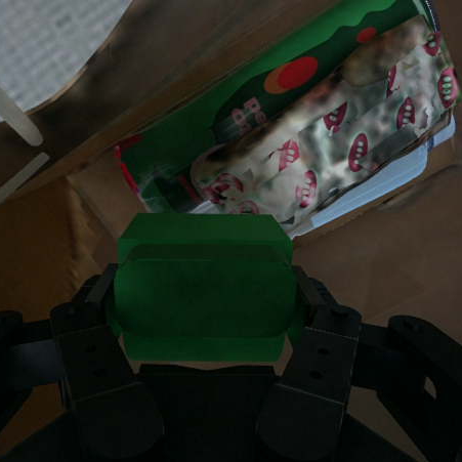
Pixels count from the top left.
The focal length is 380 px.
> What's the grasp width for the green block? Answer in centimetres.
5.8
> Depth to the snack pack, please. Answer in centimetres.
21.2
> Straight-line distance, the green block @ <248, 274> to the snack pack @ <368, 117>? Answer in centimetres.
14.4
